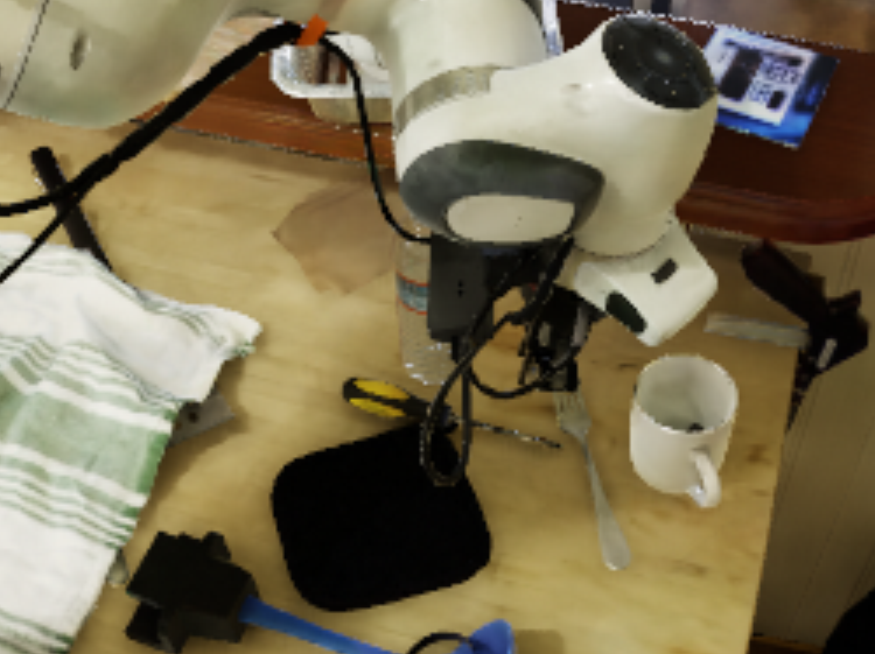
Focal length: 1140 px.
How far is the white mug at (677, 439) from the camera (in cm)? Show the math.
True size ~ 11.3 cm
Endpoints: (667, 492), (693, 356)
Size in pixels = sqrt((693 - 667)**2 + (492 - 356)**2) = 138 px
Depth = focal length * true size / size in pixels = 1140 * 11.3 / 138 = 93.3 cm
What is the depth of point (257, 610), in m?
0.813
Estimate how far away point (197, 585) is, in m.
0.810
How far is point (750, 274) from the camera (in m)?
1.003
